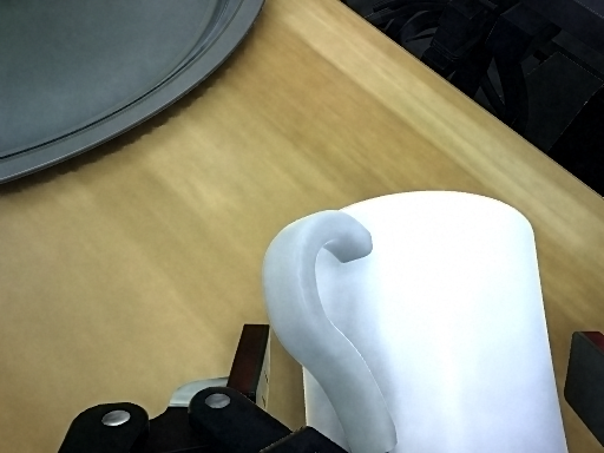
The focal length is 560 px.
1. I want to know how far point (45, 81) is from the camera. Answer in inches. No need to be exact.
9 in.
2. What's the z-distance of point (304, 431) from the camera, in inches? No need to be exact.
4 in.
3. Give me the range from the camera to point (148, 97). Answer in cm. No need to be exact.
23 cm.
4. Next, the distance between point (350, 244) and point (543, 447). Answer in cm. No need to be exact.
6 cm.
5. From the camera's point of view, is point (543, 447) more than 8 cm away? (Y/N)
Y.
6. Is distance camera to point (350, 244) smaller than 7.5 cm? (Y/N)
N.
